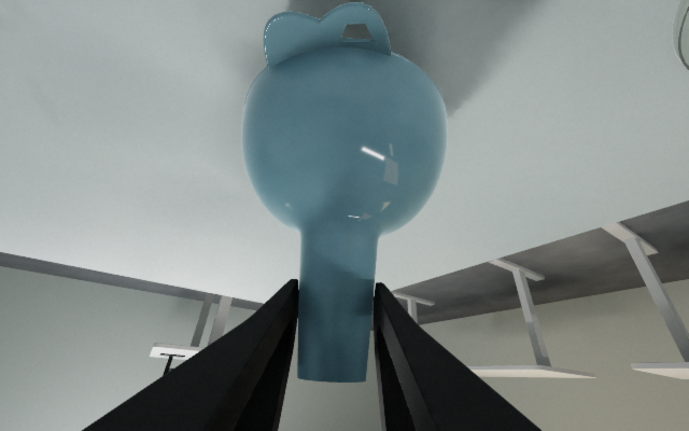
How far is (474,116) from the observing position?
0.17 metres

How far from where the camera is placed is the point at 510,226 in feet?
0.88

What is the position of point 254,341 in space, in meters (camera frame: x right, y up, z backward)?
(-0.021, -0.029, -0.066)

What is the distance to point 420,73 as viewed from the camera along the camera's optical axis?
0.11 meters

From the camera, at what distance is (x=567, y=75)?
0.462 ft

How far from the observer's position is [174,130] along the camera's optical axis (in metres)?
0.19

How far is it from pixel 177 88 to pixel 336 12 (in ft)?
0.38

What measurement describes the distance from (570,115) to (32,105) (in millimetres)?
324

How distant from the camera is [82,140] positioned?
20.0 cm

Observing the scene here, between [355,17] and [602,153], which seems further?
[602,153]

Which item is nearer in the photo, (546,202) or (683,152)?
(683,152)

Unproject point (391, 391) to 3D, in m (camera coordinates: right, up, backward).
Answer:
(0.015, -0.055, -0.088)

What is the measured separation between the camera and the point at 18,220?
0.32 metres

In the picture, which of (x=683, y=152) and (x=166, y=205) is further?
(x=166, y=205)

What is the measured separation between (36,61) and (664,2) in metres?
0.30

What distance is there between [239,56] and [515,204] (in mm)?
230

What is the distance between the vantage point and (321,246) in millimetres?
105
